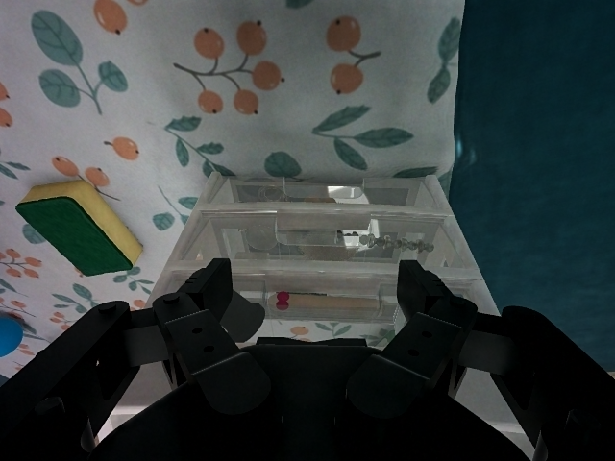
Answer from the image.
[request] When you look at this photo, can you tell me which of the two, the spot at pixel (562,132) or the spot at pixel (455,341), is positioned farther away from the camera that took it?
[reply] The spot at pixel (562,132).
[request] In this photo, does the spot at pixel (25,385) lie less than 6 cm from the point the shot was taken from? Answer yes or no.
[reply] No.
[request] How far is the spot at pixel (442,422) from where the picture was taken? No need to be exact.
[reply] About 6 cm.
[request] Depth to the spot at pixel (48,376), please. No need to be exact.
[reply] About 7 cm.
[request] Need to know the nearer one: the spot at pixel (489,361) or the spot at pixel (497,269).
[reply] The spot at pixel (489,361).
